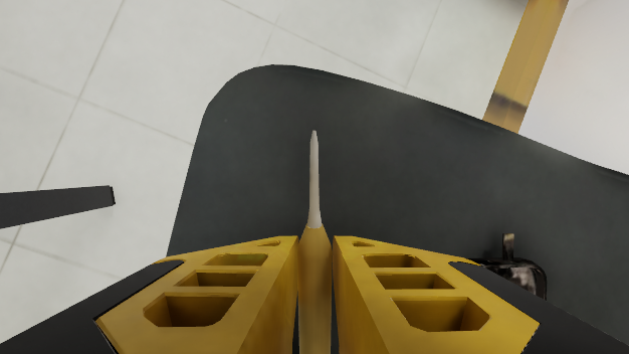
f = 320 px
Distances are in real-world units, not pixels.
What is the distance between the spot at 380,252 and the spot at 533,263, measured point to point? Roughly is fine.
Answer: Approx. 9 cm.
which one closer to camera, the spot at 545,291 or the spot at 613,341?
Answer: The spot at 613,341.
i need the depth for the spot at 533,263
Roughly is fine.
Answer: Approx. 12 cm.
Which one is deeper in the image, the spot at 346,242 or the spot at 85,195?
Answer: The spot at 85,195.
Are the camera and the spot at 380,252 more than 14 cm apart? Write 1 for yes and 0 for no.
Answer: 0
